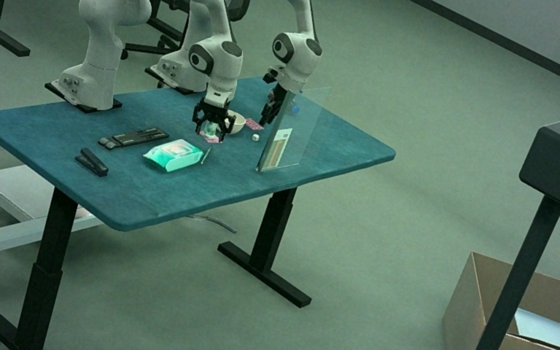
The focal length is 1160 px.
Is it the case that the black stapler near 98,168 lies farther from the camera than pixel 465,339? No.
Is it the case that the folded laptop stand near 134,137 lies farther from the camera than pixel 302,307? No.
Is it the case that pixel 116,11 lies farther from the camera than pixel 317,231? No.
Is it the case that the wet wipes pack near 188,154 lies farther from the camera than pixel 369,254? No.
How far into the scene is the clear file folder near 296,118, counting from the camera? Approx. 12.3 ft.
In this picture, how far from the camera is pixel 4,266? Approx. 13.7 ft.
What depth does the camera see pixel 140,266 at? Approx. 14.7 ft.
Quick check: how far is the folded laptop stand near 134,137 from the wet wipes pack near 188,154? Approx. 0.6 ft.
